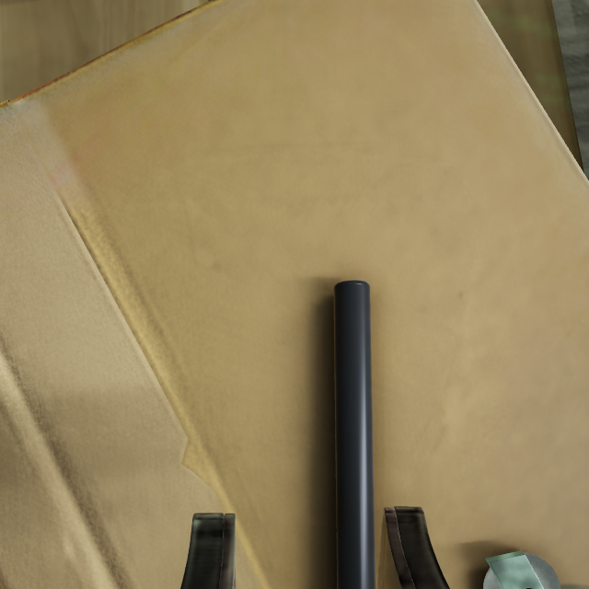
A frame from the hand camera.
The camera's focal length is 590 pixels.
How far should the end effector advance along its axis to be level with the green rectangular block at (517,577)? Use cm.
3.1 cm.

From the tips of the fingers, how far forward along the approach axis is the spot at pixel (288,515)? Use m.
0.046 m.

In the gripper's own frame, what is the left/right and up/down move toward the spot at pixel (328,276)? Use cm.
0.8 cm to the right, then 2.5 cm up.

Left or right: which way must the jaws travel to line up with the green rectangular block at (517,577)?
Right.

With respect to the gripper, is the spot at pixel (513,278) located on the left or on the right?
Right.

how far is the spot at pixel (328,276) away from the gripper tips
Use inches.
3.3 in.

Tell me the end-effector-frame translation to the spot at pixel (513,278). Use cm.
6.2 cm to the right, then 2.6 cm up, then 7.6 cm forward.

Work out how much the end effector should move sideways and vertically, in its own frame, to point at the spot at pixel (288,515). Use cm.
0.4 cm to the left, then 3.6 cm down.

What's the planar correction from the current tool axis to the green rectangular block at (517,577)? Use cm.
5.7 cm to the right, then 4.3 cm down.

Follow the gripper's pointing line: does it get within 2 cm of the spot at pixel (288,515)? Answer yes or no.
No.

